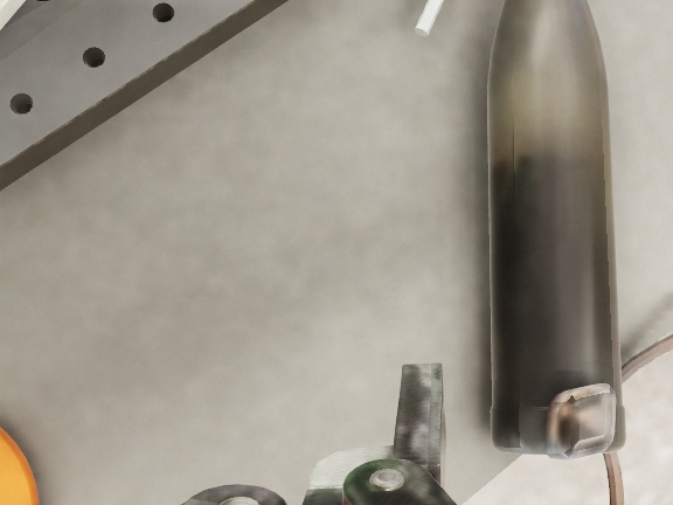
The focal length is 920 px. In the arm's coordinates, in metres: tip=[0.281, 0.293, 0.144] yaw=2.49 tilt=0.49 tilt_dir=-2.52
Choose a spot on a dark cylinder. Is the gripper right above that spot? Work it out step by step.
Dark cylinder: pixel (569, 226)
Where the gripper would land: (466, 405)
Error right in the image ≈ 0.023 m
Error up in the image ≈ 0.052 m
Image right, in the arm's axes = (cos(yaw), sin(yaw)) = (cos(2.49), sin(2.49)) = (-0.795, 0.606)
Image up, in the arm's axes = (-sin(yaw), cos(yaw)) = (-0.606, -0.795)
Move = error right × image right + error up × image up = 0.023 × (-0.795, 0.606) + 0.052 × (-0.606, -0.795) = (-0.050, -0.027) m
New position = tip + move = (0.281, 0.293) + (-0.050, -0.027) = (0.231, 0.266) m
Length of the move = √((-0.050)² + (-0.027)²) = 0.057 m
Lined up (within 0.02 m)? 0.057 ≥ 0.02, so no
